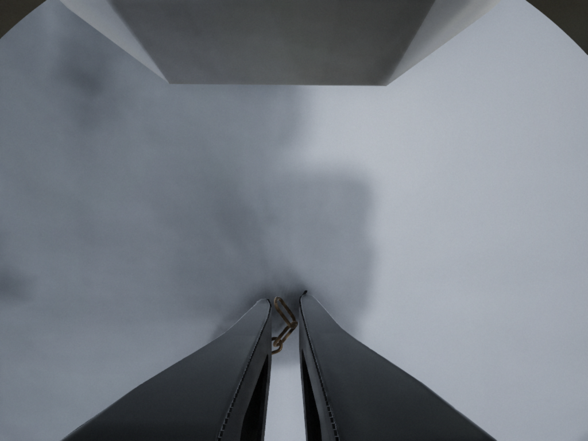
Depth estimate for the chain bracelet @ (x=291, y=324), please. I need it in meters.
It's about 0.11 meters away.

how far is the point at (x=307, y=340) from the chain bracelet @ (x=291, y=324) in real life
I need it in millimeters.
I get 35 millimeters.

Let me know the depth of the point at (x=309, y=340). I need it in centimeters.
It's 7 centimeters away.

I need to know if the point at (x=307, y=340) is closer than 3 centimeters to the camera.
no

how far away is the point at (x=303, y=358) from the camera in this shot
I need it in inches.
It's about 4 inches away.

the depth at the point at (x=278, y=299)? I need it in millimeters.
Approximately 107 millimeters.

